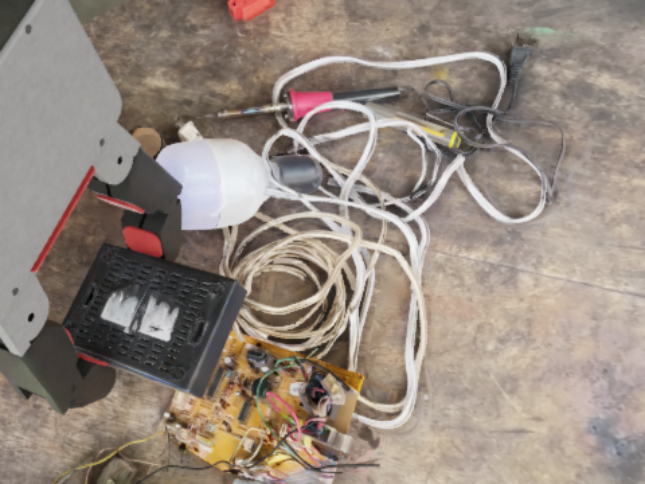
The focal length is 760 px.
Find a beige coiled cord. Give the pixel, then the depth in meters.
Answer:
(316, 248), 0.698 meters

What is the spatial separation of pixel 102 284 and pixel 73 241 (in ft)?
0.41

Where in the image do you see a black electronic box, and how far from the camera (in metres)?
(165, 301), 0.598 metres

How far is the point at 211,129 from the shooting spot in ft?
2.56

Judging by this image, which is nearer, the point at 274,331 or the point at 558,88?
the point at 274,331

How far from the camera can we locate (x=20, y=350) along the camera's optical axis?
18.36 inches

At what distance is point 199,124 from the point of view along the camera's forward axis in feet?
2.58

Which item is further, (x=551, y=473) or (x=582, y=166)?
(x=582, y=166)

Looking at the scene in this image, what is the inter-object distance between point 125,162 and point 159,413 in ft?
0.84

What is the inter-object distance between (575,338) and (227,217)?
0.33 meters

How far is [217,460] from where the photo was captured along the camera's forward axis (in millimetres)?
641

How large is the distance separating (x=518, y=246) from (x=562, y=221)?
5.1cm

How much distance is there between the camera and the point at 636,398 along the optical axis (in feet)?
2.18

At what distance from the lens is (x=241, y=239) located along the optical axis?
0.73 m

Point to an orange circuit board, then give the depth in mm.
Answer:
[265,421], 632 mm

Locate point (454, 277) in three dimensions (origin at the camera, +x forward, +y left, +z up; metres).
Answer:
(0.708, -0.123, -0.033)

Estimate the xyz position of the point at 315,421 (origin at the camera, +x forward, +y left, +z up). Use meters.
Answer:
(0.602, 0.006, -0.143)

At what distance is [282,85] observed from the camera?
0.79 meters

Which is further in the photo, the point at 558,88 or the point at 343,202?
the point at 558,88

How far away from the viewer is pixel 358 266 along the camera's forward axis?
689 millimetres
